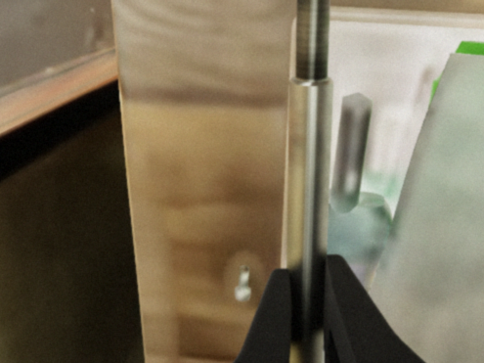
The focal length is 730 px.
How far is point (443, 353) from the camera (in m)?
0.179
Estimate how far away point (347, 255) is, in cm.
19.1
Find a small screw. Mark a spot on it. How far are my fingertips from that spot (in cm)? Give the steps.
Where the fingertips would meet: pixel (305, 283), depth ≈ 14.9 cm
Small screw: pixel (244, 290), depth ≈ 22.6 cm
Ahead = object depth - fingertip depth = 22.6 - 14.9 = 7.7 cm
Right of the fingertips ≈ -1.5 cm
Down from the fingertips ≈ 0.7 cm
Total distance = √(ahead² + right² + down²) = √(7.7² + (-1.5)² + 0.7²) = 7.9 cm
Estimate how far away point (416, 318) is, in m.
0.179
